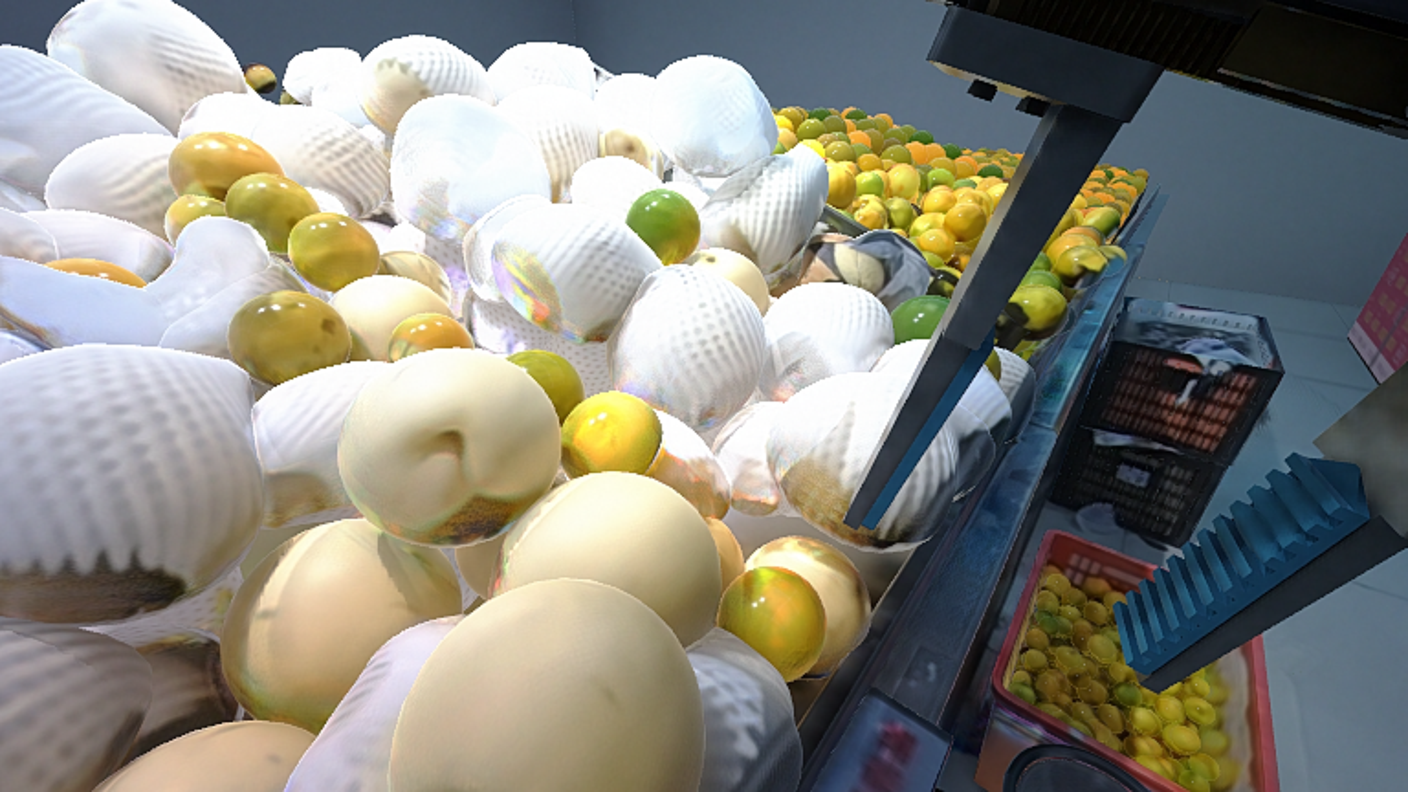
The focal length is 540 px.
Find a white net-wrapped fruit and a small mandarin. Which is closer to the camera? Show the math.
White net-wrapped fruit: at (560, 286), depth ≈ 29.4 cm
Small mandarin: at (789, 605), depth ≈ 21.8 cm
Comparison: 21.8 < 29.4
Closer: small mandarin
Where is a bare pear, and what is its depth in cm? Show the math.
Position in the image: (453, 437)
Edge pixels: (449, 348), (449, 548)
Span in the image = 548 − 348 = 200 px
Actual span ≈ 7.7 cm
Depth = focal length × actual span ÷ span in the image = 540 × 7.7 ÷ 200 = 20.8 cm
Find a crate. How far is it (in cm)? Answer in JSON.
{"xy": [1188, 382], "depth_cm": 140.4}
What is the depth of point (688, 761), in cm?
13.3
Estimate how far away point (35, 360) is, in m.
0.187
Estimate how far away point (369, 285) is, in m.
0.325
